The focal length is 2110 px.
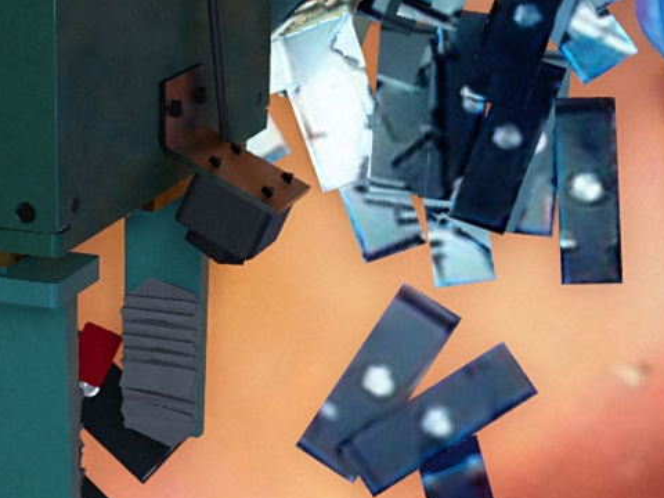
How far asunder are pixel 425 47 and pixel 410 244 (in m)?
0.066

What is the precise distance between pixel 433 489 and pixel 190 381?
9.0 centimetres

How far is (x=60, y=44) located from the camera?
0.485 m

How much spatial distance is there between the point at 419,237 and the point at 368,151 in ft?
0.107

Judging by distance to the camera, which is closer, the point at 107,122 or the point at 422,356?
the point at 107,122

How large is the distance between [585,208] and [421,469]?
9.9 centimetres

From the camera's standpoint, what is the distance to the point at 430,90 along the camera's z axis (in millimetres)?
688

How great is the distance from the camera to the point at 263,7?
0.617 metres

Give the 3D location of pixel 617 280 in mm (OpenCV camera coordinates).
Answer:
(91, 10, 674)

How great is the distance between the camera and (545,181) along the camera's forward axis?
26.87 inches

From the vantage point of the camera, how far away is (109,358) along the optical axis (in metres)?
0.677

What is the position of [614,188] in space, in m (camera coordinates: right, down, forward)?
(0.091, -0.019, 0.680)

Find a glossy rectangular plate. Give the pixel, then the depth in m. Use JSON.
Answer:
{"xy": [602, 33], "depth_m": 0.694}

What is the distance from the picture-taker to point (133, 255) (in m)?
0.624

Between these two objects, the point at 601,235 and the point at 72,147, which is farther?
the point at 601,235

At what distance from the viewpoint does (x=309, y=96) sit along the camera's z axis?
0.688 m

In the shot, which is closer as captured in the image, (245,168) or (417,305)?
(245,168)

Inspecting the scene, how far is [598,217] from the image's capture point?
678 millimetres
